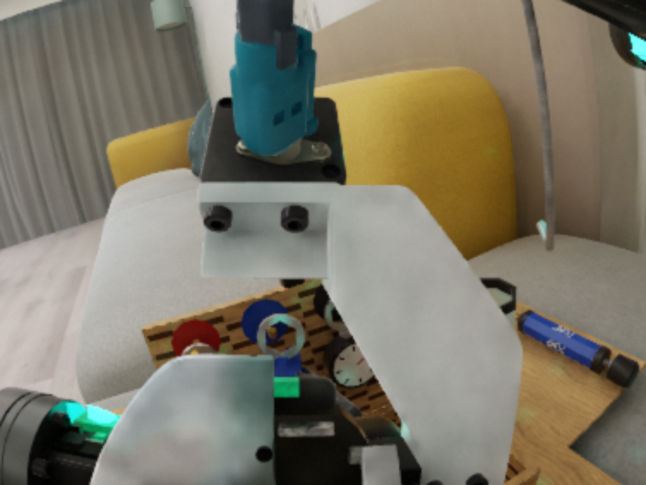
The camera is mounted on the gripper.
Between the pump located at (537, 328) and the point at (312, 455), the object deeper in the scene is the pump located at (537, 328).
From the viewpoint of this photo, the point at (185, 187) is 175.7 centimeters away.
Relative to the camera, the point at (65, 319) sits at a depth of 148.5 centimeters.
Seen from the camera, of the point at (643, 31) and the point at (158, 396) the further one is the point at (643, 31).
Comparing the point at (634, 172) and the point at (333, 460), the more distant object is the point at (634, 172).
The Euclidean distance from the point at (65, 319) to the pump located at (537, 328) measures 172.4 centimeters.
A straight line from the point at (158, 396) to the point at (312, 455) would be 3.4 centimeters long.
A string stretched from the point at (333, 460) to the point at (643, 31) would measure 16.5 centimeters.
